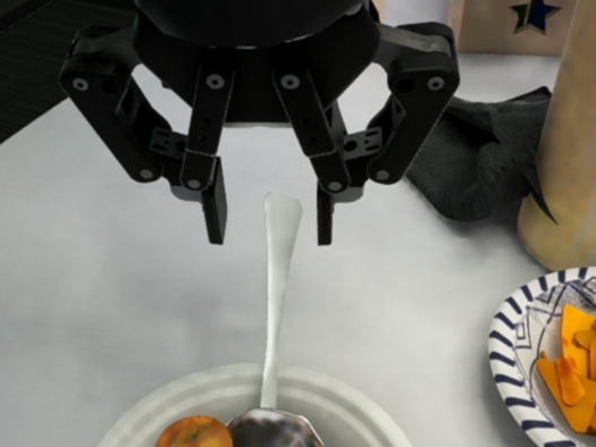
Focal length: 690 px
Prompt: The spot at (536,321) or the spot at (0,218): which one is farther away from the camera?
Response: Between the spot at (536,321) and the spot at (0,218), the object deeper in the scene is the spot at (0,218).

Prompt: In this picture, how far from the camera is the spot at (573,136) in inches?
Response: Looking through the camera, the spot at (573,136) is about 15.3 inches away.

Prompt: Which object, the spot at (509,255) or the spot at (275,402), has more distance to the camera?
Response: Between the spot at (509,255) and the spot at (275,402), the more distant from the lens is the spot at (509,255).

